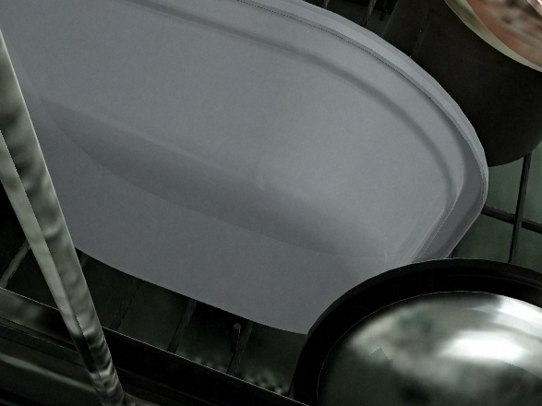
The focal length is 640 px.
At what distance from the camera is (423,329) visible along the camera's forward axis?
0.458ft

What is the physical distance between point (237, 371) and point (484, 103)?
0.15m

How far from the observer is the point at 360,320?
148mm

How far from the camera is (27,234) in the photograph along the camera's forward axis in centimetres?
7.3

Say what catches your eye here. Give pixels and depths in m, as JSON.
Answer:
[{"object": "black dish rack", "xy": [92, 364], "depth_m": 0.108}]

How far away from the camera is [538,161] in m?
0.34

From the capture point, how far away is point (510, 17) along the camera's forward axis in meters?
0.18

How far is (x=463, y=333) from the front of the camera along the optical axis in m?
0.14

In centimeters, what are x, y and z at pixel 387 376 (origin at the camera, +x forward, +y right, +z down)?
(14.4, 2.6, 3.8)

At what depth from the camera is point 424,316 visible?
5.51 inches

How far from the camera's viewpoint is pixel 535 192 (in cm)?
32.6

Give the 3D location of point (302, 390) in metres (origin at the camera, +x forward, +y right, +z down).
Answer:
(0.159, 0.008, 0.046)
